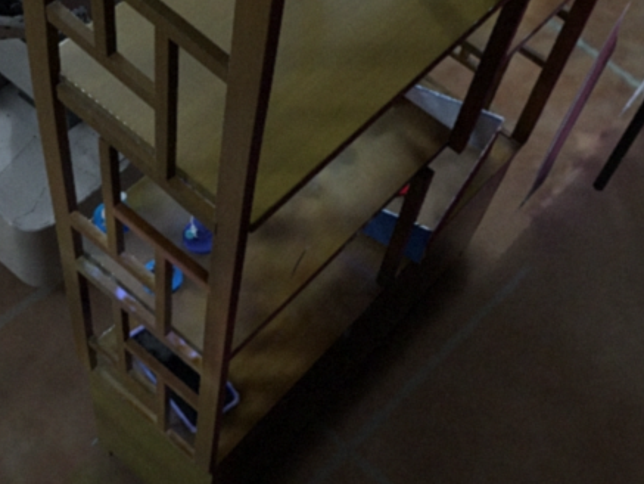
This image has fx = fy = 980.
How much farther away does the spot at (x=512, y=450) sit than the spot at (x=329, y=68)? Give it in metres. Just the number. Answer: 0.87
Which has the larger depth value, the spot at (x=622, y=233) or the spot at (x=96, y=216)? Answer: spot at (x=622, y=233)
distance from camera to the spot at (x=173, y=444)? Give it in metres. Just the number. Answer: 1.32
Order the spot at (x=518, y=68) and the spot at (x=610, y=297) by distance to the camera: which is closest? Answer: spot at (x=610, y=297)
